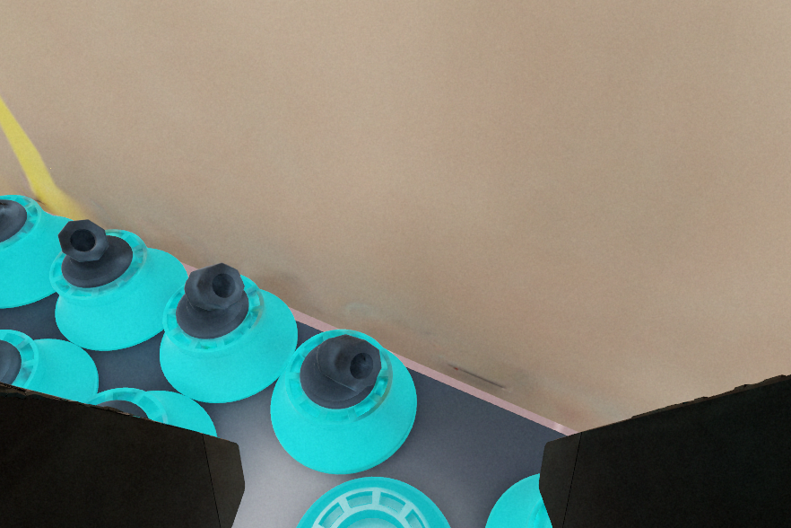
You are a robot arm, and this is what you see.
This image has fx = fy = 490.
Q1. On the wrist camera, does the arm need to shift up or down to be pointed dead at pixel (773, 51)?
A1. up

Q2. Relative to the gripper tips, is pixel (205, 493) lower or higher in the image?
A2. Lower

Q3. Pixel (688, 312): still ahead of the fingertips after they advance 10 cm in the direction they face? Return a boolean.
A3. False

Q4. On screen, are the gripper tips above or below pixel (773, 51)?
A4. Below

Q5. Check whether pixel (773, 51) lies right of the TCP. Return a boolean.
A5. True

